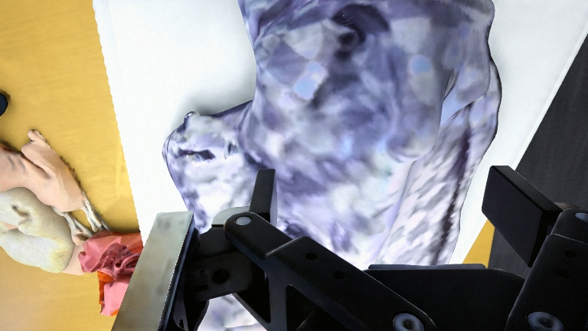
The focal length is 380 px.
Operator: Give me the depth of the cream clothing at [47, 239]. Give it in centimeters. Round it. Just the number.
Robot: 50
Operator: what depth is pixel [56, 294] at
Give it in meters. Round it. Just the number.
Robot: 0.63
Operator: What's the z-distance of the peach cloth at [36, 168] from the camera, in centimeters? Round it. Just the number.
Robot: 45
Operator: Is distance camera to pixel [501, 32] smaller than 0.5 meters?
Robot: yep
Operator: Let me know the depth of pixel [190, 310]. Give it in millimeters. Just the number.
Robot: 113
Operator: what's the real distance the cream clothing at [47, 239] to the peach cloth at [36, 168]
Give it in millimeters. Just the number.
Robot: 111
